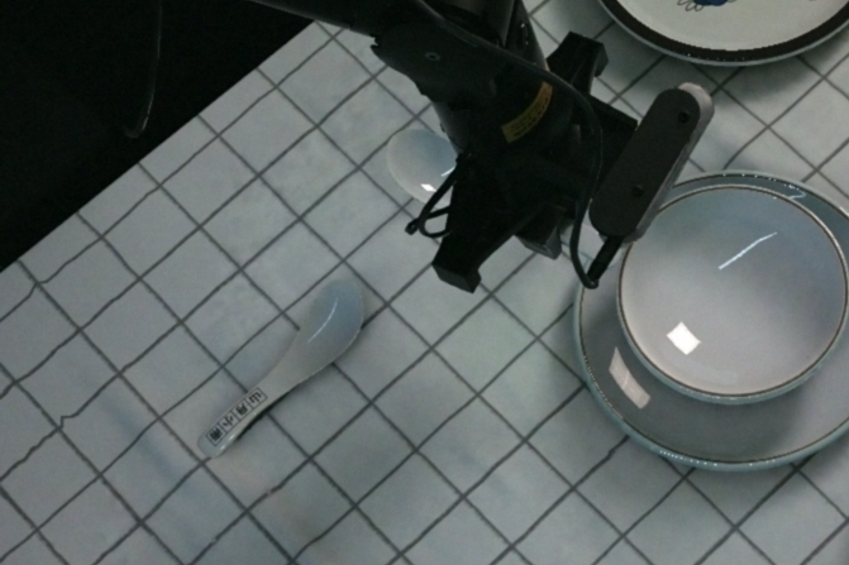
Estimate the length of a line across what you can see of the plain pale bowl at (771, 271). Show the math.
Real size ≈ 12.7 cm
Opposite edges: (661, 380), (807, 209)
Apparent size = √((807 − 661)² + (380 − 209)²) = 225 px
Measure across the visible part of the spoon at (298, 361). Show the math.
Real size ≈ 12.2 cm
Opposite edges: (221, 456), (358, 289)
Apparent size = √((358 − 221)² + (456 − 289)²) = 216 px
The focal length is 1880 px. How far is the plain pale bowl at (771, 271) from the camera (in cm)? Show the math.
Depth = focal length × real size ÷ apparent size = 1880 × 12.7 ÷ 225 = 106.1 cm
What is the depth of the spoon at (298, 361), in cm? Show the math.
Depth = focal length × real size ÷ apparent size = 1880 × 12.2 ÷ 216 = 106.2 cm
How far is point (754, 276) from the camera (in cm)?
105.5
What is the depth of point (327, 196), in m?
1.121
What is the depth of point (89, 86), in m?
1.561
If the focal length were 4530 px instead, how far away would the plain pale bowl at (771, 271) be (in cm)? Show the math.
Depth = focal length × real size ÷ apparent size = 4530 × 12.7 ÷ 225 = 255.7 cm
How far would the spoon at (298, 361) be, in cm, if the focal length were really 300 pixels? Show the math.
Depth = focal length × real size ÷ apparent size = 300 × 12.2 ÷ 216 = 16.9 cm
